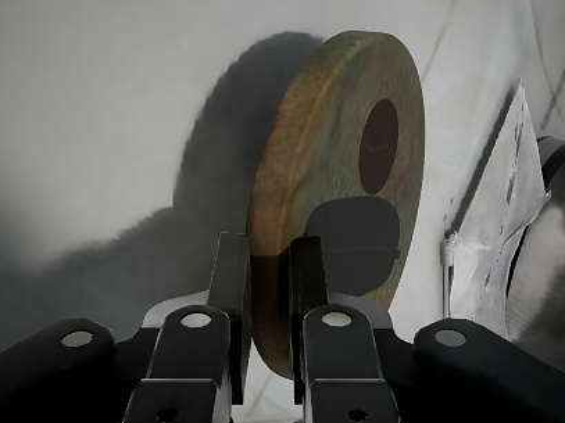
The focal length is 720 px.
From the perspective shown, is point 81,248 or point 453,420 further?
point 81,248

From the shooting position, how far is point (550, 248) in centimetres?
36.9

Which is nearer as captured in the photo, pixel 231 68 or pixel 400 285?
pixel 231 68

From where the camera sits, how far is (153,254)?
0.195m

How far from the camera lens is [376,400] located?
0.098 meters

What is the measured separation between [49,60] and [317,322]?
0.083 metres

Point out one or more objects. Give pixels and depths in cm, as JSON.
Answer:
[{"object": "small plastic bag", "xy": [474, 251], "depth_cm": 36.1}]

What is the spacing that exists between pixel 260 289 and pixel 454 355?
61 mm

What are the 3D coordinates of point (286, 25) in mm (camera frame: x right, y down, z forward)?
(1, -56, 216)

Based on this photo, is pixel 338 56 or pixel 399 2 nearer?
pixel 338 56

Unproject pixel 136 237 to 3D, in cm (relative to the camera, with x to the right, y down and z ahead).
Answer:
(-3.8, 0.7, 18.9)

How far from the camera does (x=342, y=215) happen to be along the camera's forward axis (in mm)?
188

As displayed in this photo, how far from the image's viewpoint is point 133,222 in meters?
0.187

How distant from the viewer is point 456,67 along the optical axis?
12.38 inches

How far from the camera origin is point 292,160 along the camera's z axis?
0.522 feet

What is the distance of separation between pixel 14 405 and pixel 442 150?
0.821ft

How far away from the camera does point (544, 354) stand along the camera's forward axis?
0.374 metres

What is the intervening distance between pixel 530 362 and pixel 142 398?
60mm
